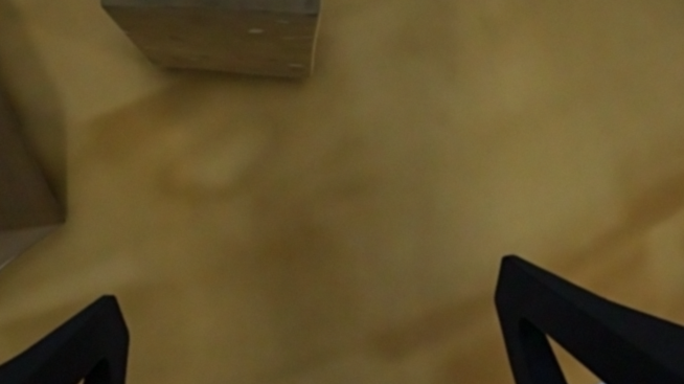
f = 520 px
From the tips of the fingers, how far forward along the approach axis is the point at [279, 200]?
10.4 cm

Give the lateral move that would center the gripper on the point at [279, 200].
0.8 cm to the left

